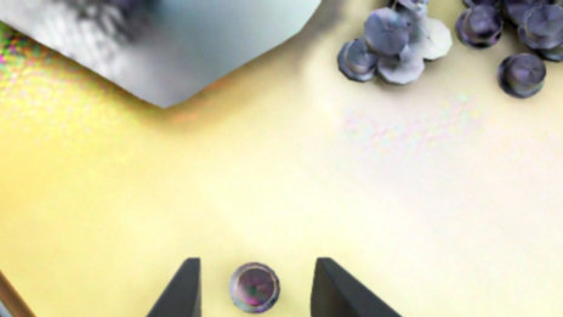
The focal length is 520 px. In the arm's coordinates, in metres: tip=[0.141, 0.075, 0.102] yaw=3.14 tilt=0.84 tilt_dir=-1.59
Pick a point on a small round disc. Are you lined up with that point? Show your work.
Small round disc: at (248, 284)
Spot straight below the gripper: (250, 286)
Gap right in the picture ≈ -0.001 m
Gap up in the picture ≈ 0.001 m
Picture right, in the arm's axes = (cos(yaw), sin(yaw)) = (cos(3.14), sin(3.14)) = (-1.000, 0.002)
Picture up, in the arm's axes = (-sin(yaw), cos(yaw)) = (-0.002, -1.000)
Move = gap right * picture right + gap up * picture up = -0.001 * (-1.000, 0.002) + 0.001 * (-0.002, -1.000) = (0.001, -0.001) m
New position = tip + move = (0.141, 0.075) + (0.001, -0.001) = (0.142, 0.074) m
Distance to move = sqrt(0.001^2 + (-0.001)^2) = 0.001 m
Lined up (within 0.02 m)? 0.001 < 0.02, so yes
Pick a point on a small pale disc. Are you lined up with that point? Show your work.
Small pale disc: at (399, 66)
Spot straight below the gripper: (250, 286)
Gap right in the picture ≈ 0.042 m
Gap up in the picture ≈ 0.060 m
Picture right, in the arm's axes = (cos(yaw), sin(yaw)) = (cos(3.14), sin(3.14)) = (-1.000, 0.002)
Picture up, in the arm's axes = (-sin(yaw), cos(yaw)) = (-0.002, -1.000)
Move = gap right * picture right + gap up * picture up = 0.042 * (-1.000, 0.002) + 0.060 * (-0.002, -1.000) = (-0.042, -0.060) m
New position = tip + move = (0.141, 0.075) + (-0.042, -0.060) = (0.099, 0.015) m
Distance to move = sqrt((-0.042)^2 + (-0.060)^2) = 0.073 m
Lined up (within 0.02 m)? 0.073 >= 0.02, so no
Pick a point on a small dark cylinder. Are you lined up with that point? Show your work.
Small dark cylinder: at (517, 72)
Spot straight below the gripper: (250, 286)
Gap right in the picture ≈ 0.074 m
Gap up in the picture ≈ 0.059 m
Picture right, in the arm's axes = (cos(yaw), sin(yaw)) = (cos(3.14), sin(3.14)) = (-1.000, 0.002)
Picture up, in the arm's axes = (-sin(yaw), cos(yaw)) = (-0.002, -1.000)
Move = gap right * picture right + gap up * picture up = 0.074 * (-1.000, 0.002) + 0.059 * (-0.002, -1.000) = (-0.074, -0.059) m
New position = tip + move = (0.141, 0.075) + (-0.074, -0.059) = (0.067, 0.016) m
Distance to move = sqrt((-0.074)^2 + (-0.059)^2) = 0.095 m
Lined up (within 0.02 m)? 0.095 >= 0.02, so no
